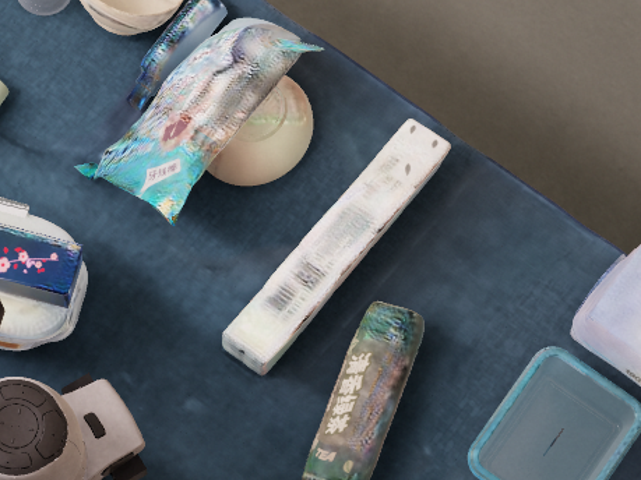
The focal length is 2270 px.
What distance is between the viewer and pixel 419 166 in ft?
6.828

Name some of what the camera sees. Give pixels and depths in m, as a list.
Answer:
- white long box [271, 314]: 2.044 m
- dark blue box [32, 278]: 1.958 m

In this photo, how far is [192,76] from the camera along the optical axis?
206.9 centimetres

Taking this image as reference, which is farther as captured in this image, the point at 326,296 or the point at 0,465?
the point at 326,296

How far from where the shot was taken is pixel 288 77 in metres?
2.152

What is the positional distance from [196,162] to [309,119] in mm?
157

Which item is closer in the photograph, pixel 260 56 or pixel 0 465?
pixel 0 465

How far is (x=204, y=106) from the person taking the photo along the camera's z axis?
205.3 centimetres

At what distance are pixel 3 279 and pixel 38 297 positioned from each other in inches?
1.54

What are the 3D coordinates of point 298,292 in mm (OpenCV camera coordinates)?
(-20, 47, 2050)

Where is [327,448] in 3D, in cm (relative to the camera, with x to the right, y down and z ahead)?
(0.6, 18.7, 203.4)

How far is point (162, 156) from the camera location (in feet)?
6.701

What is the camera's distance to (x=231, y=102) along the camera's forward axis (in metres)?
2.053

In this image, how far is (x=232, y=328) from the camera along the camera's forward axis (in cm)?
203.9

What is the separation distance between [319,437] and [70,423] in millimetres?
459

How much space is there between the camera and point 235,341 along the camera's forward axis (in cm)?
203.6

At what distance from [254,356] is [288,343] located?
5.2cm
